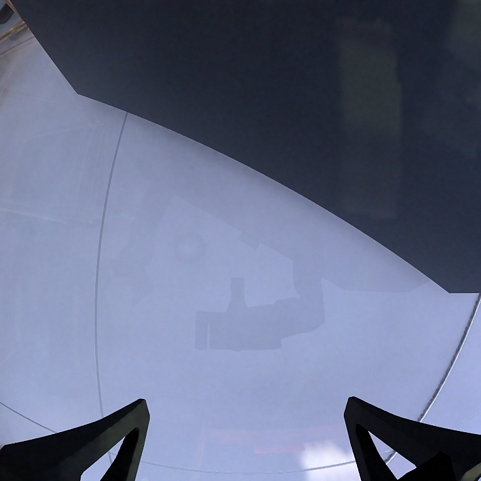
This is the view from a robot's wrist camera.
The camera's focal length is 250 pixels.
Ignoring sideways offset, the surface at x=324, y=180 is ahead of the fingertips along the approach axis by 7.9 centimeters.
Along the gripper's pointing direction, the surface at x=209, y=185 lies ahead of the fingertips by 16.2 centimeters.
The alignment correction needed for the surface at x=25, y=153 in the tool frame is 31.5 centimeters left and 19.1 centimeters up.
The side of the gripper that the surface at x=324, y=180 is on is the right.
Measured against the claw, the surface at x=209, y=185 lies left.
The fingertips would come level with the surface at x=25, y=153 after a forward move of 17.6 centimeters.
